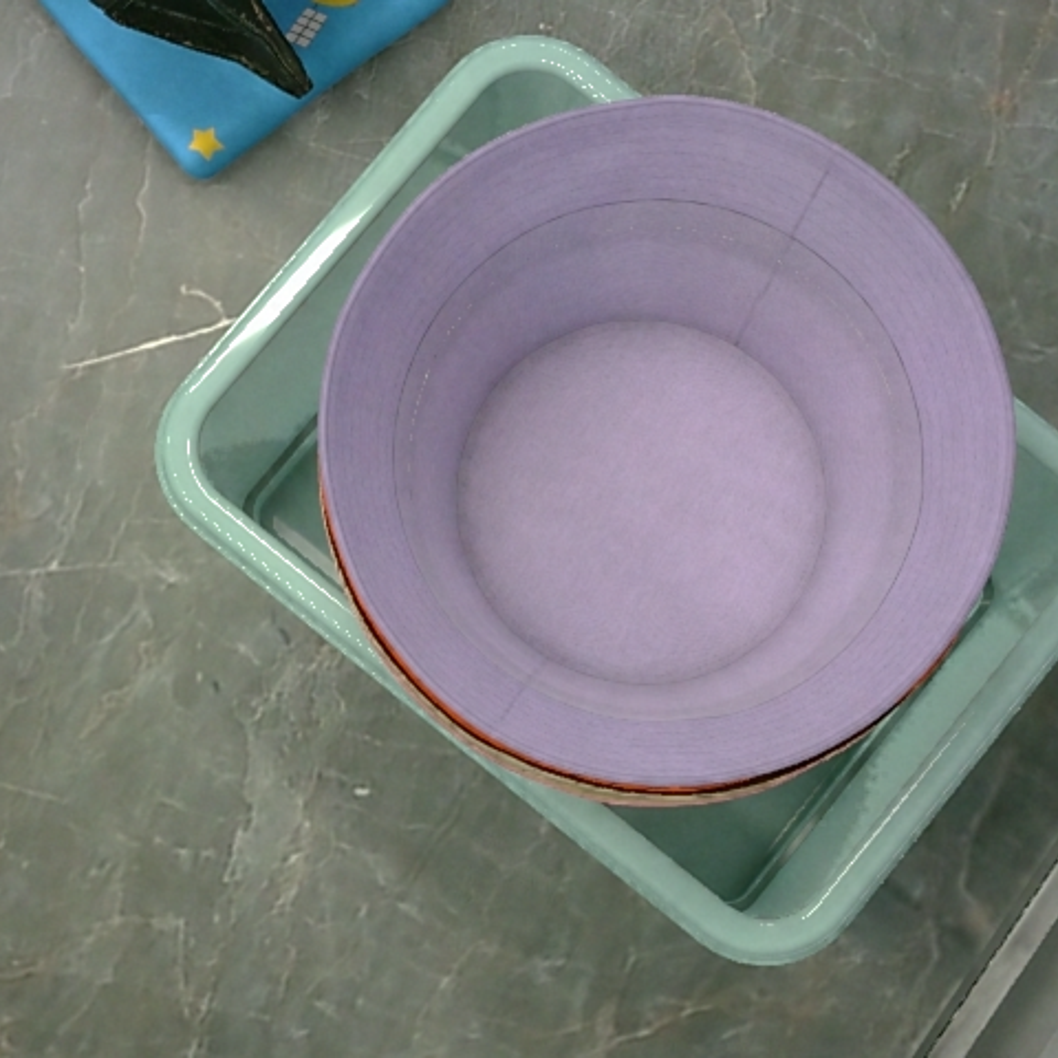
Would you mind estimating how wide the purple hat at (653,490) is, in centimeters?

23

